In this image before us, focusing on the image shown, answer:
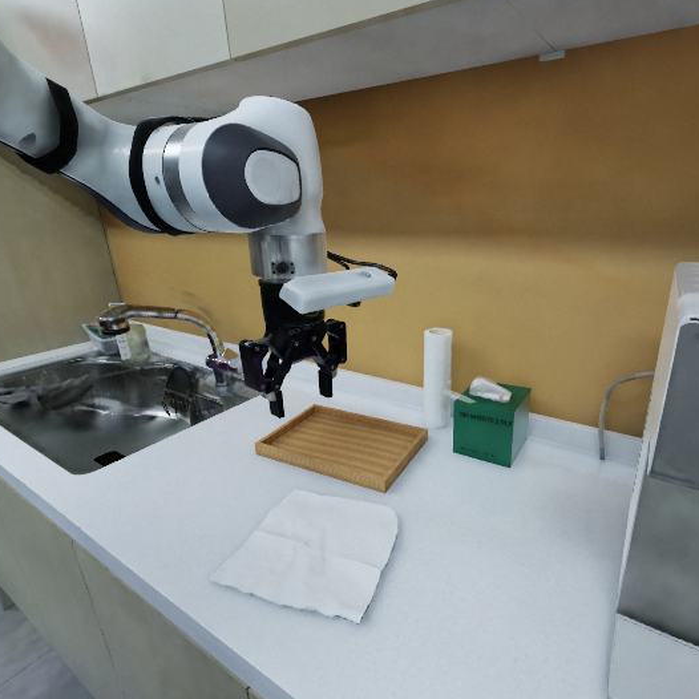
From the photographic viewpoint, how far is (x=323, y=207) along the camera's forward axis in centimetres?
102.1

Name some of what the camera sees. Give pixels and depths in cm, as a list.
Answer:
- white paper roll [441,354]: 83.0 cm
- faucet [114,327]: 105.1 cm
- green tissue box [505,423]: 71.1 cm
- white towel [320,572]: 56.0 cm

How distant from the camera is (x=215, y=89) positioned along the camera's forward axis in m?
0.87

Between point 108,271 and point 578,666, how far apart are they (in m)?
1.86

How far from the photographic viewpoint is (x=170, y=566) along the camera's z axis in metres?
0.61

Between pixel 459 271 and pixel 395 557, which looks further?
pixel 459 271

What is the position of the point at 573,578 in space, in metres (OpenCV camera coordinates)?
(0.293, 0.297, 0.504)

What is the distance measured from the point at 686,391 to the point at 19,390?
69.50 inches

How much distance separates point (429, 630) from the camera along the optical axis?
0.47 m

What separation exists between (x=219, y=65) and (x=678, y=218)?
0.76 meters

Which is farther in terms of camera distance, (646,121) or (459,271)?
(459,271)

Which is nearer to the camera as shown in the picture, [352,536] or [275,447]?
[352,536]

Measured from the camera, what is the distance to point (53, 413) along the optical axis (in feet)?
5.13

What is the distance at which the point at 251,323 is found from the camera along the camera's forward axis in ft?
4.35

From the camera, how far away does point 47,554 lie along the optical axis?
3.195 ft

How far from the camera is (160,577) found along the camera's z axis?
595 millimetres

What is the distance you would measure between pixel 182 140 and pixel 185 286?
1.20 metres

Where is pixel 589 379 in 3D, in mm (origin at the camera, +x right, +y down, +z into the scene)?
(459, 56, 731)
